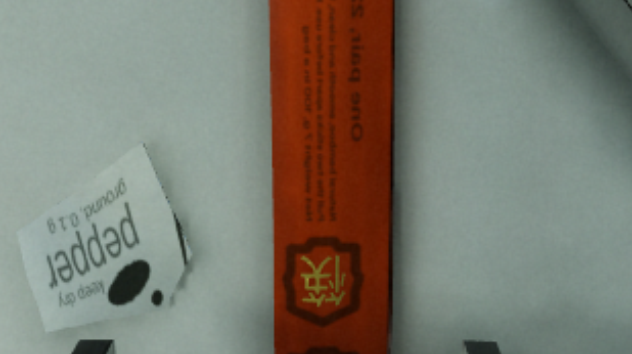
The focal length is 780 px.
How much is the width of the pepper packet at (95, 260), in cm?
4 cm
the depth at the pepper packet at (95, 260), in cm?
19 cm
